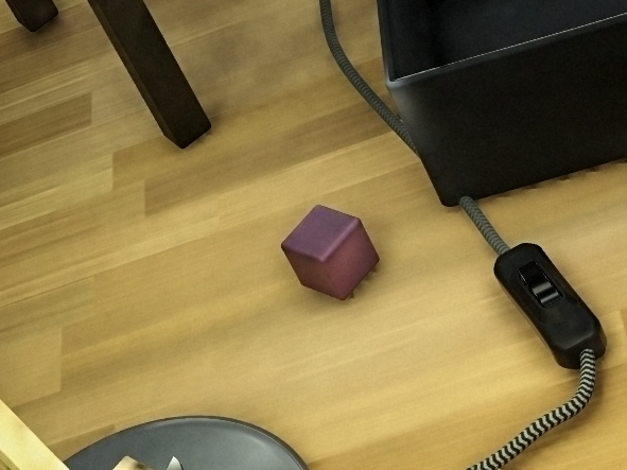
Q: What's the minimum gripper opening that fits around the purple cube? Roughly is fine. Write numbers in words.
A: three centimetres
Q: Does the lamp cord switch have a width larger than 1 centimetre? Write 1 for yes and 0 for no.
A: 1
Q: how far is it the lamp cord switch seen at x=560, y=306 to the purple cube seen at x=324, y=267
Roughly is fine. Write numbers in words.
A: eleven centimetres
